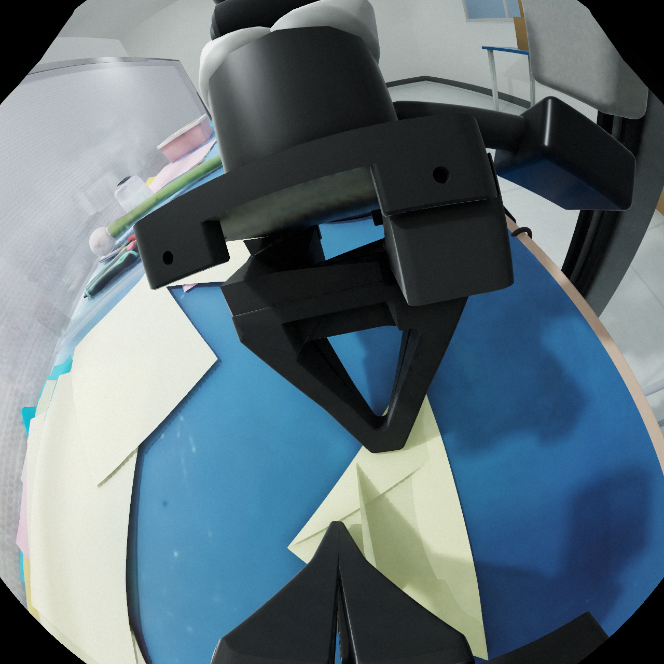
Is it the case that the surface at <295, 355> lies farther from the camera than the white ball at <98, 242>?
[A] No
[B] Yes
[A] No
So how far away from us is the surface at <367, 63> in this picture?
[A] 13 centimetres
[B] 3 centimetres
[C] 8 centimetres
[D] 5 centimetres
[D] 5 centimetres
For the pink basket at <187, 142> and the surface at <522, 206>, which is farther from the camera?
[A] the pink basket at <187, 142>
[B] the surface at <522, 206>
[B] the surface at <522, 206>
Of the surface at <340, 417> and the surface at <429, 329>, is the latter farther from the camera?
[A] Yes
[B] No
[B] No
